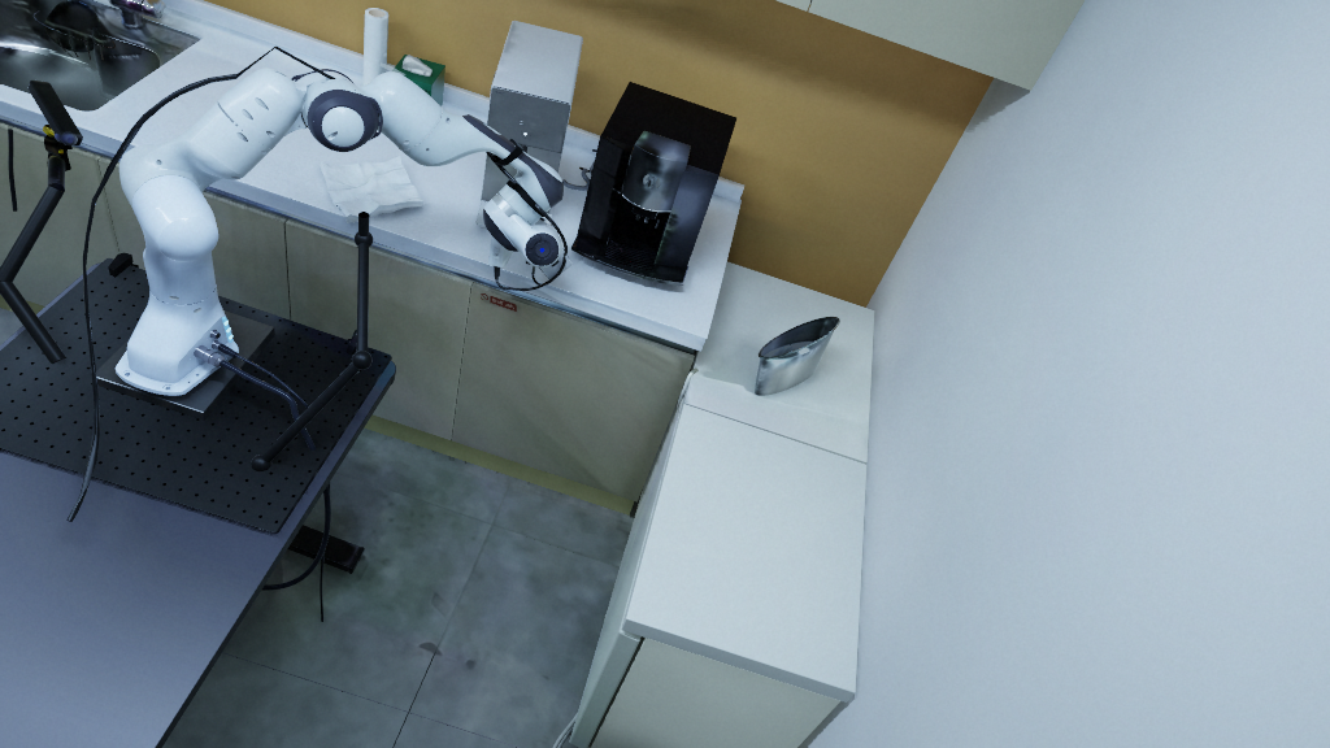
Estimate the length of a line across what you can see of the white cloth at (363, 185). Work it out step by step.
Physical span ≈ 19.6 cm
Edge pixels: (329, 194), (407, 175)
Span in pixels = √((407 - 329)² + (194 - 175)²) = 80 px
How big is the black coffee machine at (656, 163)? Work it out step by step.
Physical span ≈ 46.2 cm
Edge pixels: (620, 272), (679, 97)
Span in pixels = √((679 - 620)² + (272 - 97)²) = 185 px
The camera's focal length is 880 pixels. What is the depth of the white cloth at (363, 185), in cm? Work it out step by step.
Distance = focal length × physical span / span in pixels = 880 × 19.6 / 80 = 215.6 cm
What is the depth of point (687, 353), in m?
2.164
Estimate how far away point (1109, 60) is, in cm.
150.7
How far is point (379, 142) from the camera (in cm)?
228.4
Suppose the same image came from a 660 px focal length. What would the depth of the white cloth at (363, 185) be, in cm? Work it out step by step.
Distance = focal length × physical span / span in pixels = 660 × 19.6 / 80 = 161.7 cm
